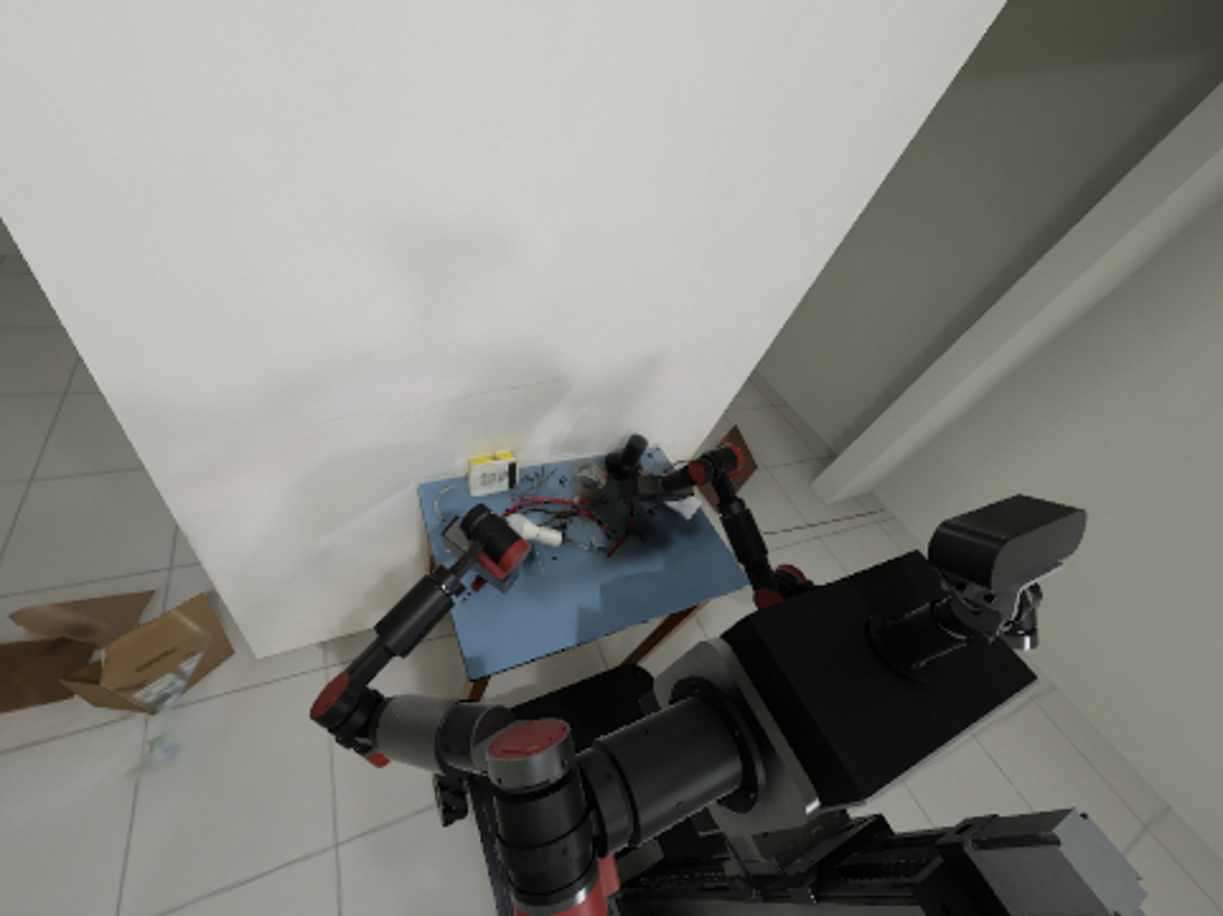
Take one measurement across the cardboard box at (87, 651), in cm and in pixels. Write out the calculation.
True size ≈ 26.9 cm
Edges: (85, 600), (91, 704)
Size in pixels = sqrt((91 - 85)^2 + (704 - 600)^2) = 104 px
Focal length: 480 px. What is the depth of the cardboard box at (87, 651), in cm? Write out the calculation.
Depth = focal length * true size / size in pixels = 480 * 26.9 / 104 = 124.2 cm
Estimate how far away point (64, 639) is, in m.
1.264
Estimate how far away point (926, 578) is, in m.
0.560
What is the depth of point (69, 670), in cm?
126.4
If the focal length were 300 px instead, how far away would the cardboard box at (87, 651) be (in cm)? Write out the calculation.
Depth = focal length * true size / size in pixels = 300 * 26.9 / 104 = 77.6 cm
